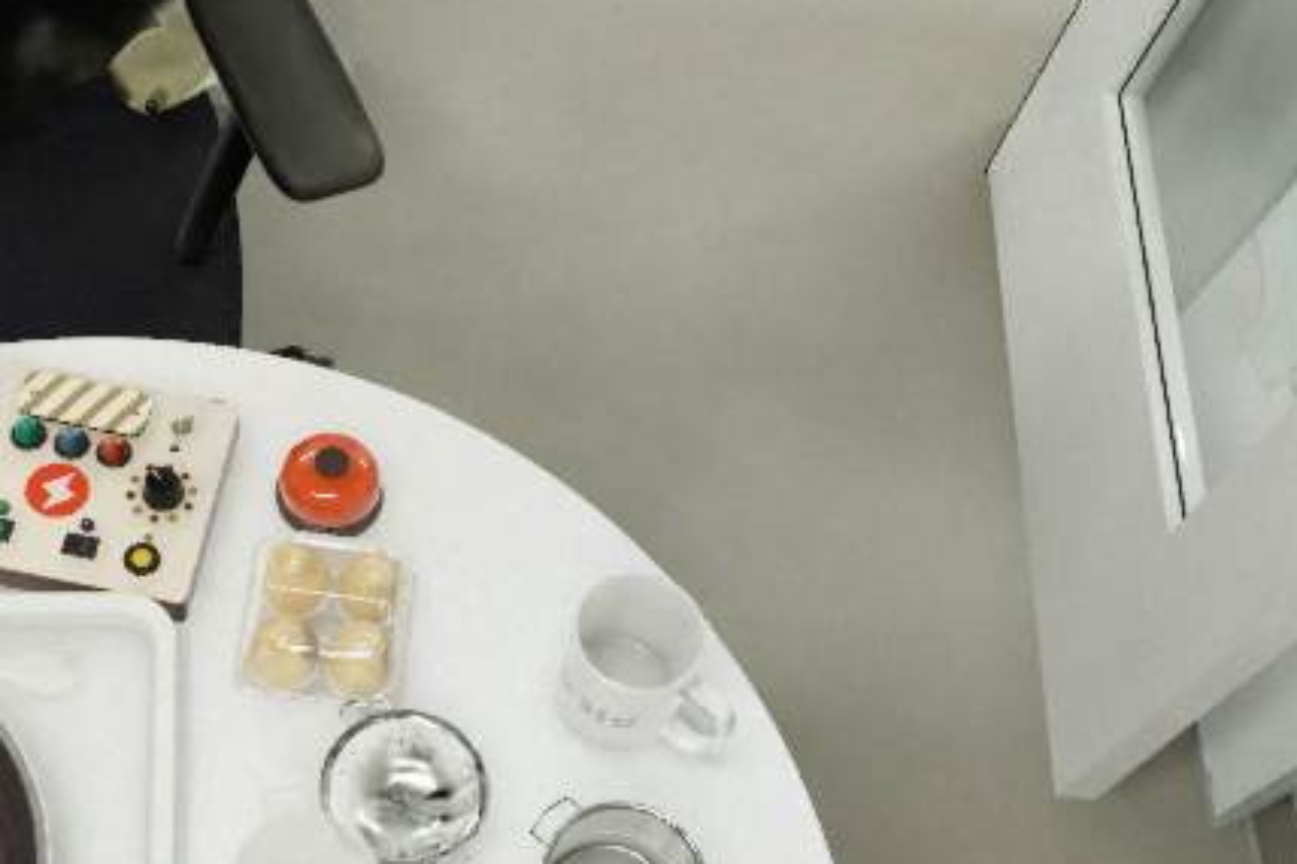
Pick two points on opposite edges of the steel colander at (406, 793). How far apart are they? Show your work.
True size ~ 10.1 cm
Opposite edges: (321, 767), (484, 818)
Size in pixels = sqrt((484 - 321)**2 + (818 - 767)**2) = 171 px
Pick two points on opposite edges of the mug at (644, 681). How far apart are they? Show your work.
True size ~ 11.5 cm
Opposite edges: (640, 748), (652, 573)
Size in pixels = sqrt((652 - 640)**2 + (748 - 573)**2) = 175 px
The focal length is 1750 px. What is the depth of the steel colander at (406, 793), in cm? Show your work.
Distance from the camera = focal length * true size / size in pixels = 1750 * 10.1 / 171 = 103.4 cm
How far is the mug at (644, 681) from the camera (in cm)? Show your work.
Distance from the camera = focal length * true size / size in pixels = 1750 * 11.5 / 175 = 115.0 cm
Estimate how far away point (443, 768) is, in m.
1.073
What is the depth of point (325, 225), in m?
2.168
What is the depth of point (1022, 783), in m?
1.954
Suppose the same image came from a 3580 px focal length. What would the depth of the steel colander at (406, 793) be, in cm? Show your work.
Distance from the camera = focal length * true size / size in pixels = 3580 * 10.1 / 171 = 211.5 cm
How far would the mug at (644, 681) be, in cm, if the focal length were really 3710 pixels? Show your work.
Distance from the camera = focal length * true size / size in pixels = 3710 * 11.5 / 175 = 243.8 cm
